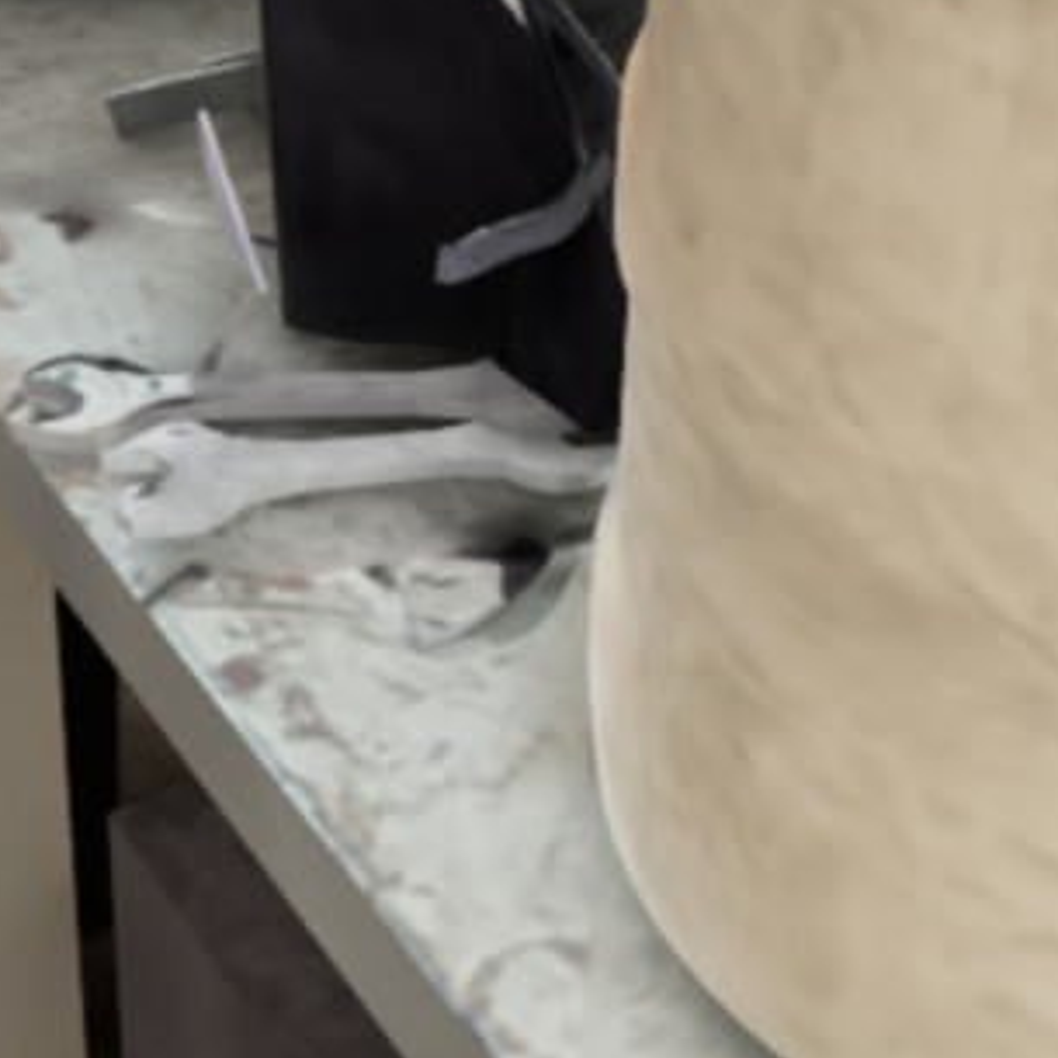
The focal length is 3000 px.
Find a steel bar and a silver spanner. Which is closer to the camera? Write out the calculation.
Steel bar: at (248, 74), depth ≈ 91.5 cm
Silver spanner: at (105, 411), depth ≈ 80.4 cm
Comparison: 80.4 < 91.5
Answer: silver spanner
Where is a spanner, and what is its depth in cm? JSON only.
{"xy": [244, 466], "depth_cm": 78.7}
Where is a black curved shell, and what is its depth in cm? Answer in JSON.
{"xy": [365, 46], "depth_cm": 81.8}
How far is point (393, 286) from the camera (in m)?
0.827
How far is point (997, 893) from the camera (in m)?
0.544
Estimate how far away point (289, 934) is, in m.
1.133
